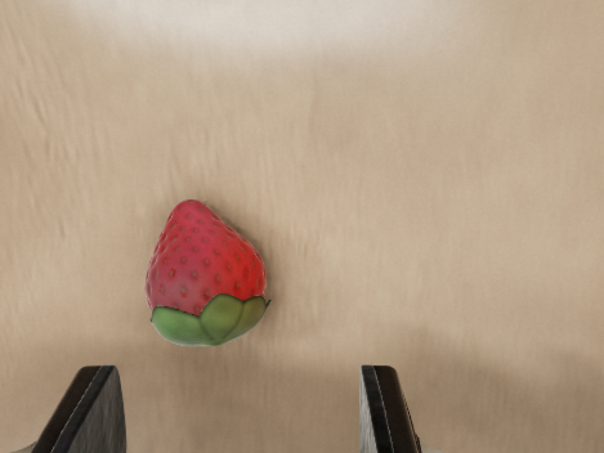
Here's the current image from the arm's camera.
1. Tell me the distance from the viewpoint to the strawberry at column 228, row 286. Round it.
19cm
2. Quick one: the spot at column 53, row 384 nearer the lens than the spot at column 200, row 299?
no
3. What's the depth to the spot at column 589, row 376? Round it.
17cm
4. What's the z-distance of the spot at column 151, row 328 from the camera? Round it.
23cm
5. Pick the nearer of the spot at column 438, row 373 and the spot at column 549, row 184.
the spot at column 549, row 184
